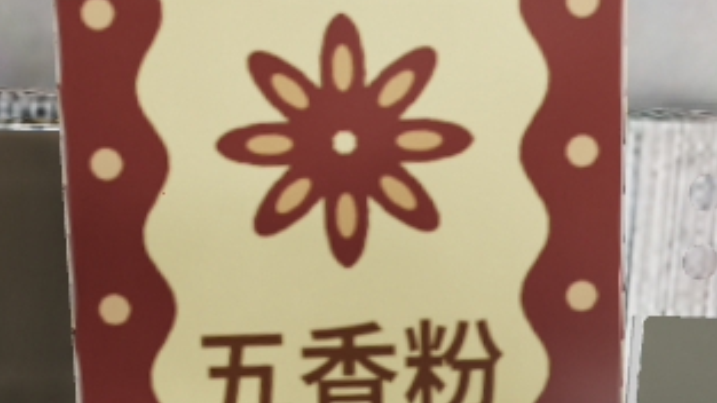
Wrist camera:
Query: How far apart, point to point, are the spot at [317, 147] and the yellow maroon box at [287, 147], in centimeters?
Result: About 0.3 centimetres.
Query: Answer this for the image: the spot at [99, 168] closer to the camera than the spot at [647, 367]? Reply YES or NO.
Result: YES.
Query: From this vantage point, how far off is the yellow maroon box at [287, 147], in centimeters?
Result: About 13.8 centimetres.
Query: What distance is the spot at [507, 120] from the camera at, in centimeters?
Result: About 13.7 centimetres.
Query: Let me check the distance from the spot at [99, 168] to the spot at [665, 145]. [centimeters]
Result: About 10.3 centimetres.
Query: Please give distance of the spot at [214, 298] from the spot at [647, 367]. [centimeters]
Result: About 10.0 centimetres.
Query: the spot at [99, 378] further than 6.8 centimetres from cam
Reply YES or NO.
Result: YES.
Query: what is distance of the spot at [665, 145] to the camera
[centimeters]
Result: About 21.0 centimetres.
